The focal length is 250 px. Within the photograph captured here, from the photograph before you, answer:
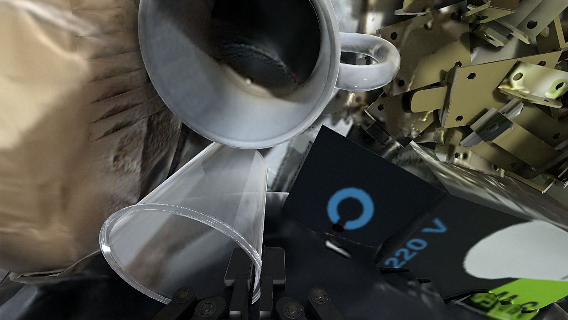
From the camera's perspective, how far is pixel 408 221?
0.15 m

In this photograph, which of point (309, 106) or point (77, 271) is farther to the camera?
point (77, 271)

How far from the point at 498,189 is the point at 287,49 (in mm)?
167

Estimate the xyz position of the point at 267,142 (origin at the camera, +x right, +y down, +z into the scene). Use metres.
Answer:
(-0.008, -0.008, 0.117)

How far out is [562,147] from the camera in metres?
0.16

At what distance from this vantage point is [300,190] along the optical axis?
173mm

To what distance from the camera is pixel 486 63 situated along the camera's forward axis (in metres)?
0.14

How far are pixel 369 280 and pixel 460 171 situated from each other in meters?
0.10

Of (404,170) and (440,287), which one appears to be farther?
(440,287)

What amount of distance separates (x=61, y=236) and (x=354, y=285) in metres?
0.17

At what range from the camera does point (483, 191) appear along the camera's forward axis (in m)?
0.15

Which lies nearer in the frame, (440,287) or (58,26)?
(58,26)

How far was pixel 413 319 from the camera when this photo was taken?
0.15 meters

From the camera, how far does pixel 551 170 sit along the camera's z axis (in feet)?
0.54

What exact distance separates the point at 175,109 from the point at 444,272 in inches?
7.61

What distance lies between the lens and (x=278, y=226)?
19.0 cm

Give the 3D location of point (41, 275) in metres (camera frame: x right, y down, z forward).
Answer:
(-0.160, 0.076, 0.163)
